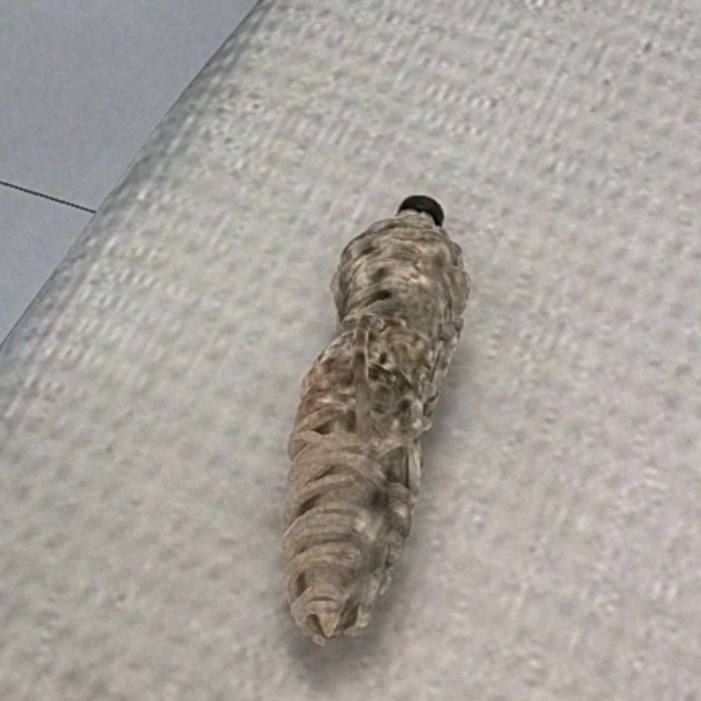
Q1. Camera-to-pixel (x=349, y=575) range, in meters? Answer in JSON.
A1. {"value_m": 0.523}

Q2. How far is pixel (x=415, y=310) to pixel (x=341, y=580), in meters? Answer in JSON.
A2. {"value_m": 0.084}

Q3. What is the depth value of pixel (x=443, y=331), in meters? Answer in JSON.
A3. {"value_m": 0.568}

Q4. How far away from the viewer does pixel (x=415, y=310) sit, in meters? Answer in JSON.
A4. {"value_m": 0.563}

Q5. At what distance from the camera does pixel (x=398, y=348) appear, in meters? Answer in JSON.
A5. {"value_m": 0.557}

